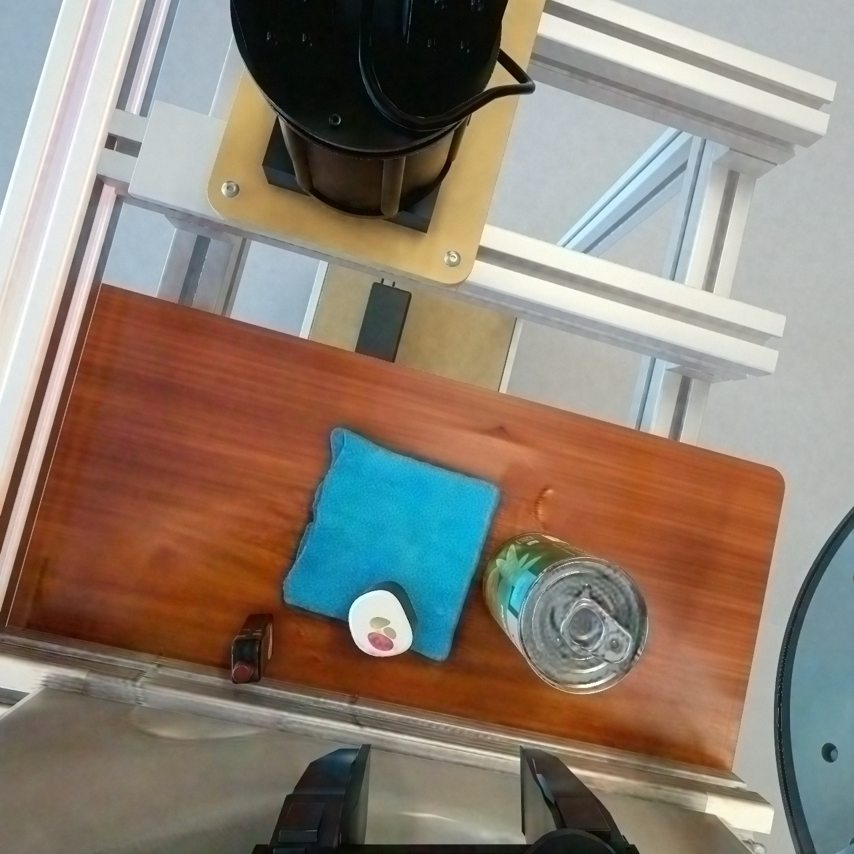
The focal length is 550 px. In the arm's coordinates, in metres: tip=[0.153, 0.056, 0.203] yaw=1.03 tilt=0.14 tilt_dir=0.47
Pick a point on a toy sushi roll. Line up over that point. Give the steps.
Toy sushi roll: pixel (378, 612)
Where the gripper would land: (410, 646)
Error right in the image ≈ -0.018 m
Error up in the image ≈ 0.021 m
Image right, in the arm's axes = (cos(yaw), sin(yaw)) = (cos(1.03), sin(1.03)) = (0.515, 0.857)
Image up, in the arm's axes = (-sin(yaw), cos(yaw)) = (-0.857, 0.515)
Move = error right × image right + error up × image up = -0.018 × (0.515, 0.857) + 0.021 × (-0.857, 0.515) = (-0.027, -0.005) m
New position = tip + move = (0.153, 0.056) + (-0.027, -0.005) = (0.126, 0.051) m
Distance to move = √((-0.027)² + (-0.005)²) = 0.027 m
Lined up before moving (within 0.02 m)? 0.027 ≥ 0.02, so no
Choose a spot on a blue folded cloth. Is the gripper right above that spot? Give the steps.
Blue folded cloth: pixel (355, 532)
Where the gripper would land: (410, 646)
Error right in the image ≈ -0.031 m
Error up in the image ≈ 0.059 m
Image right, in the arm's axes = (cos(yaw), sin(yaw)) = (cos(1.03), sin(1.03)) = (0.515, 0.857)
Image up, in the arm's axes = (-sin(yaw), cos(yaw)) = (-0.857, 0.515)
Move = error right × image right + error up × image up = -0.031 × (0.515, 0.857) + 0.059 × (-0.857, 0.515) = (-0.067, 0.004) m
New position = tip + move = (0.153, 0.056) + (-0.067, 0.004) = (0.086, 0.060) m
Distance to move = √((-0.067)² + 0.004²) = 0.067 m
Lined up (within 0.02 m)? 0.067 ≥ 0.02, so no
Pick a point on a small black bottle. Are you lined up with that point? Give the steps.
Small black bottle: pixel (259, 641)
Where the gripper would land: (410, 646)
Error right in the image ≈ -0.081 m
Error up in the image ≈ 0.009 m
Image right, in the arm's axes = (cos(yaw), sin(yaw)) = (cos(1.03), sin(1.03)) = (0.515, 0.857)
Image up, in the arm's axes = (-sin(yaw), cos(yaw)) = (-0.857, 0.515)
Move = error right × image right + error up × image up = -0.081 × (0.515, 0.857) + 0.009 × (-0.857, 0.515) = (-0.049, -0.065) m
New position = tip + move = (0.153, 0.056) + (-0.049, -0.065) = (0.104, -0.009) m
Distance to move = √((-0.049)² + (-0.065)²) = 0.081 m
Lined up (within 0.02 m)? 0.081 ≥ 0.02, so no
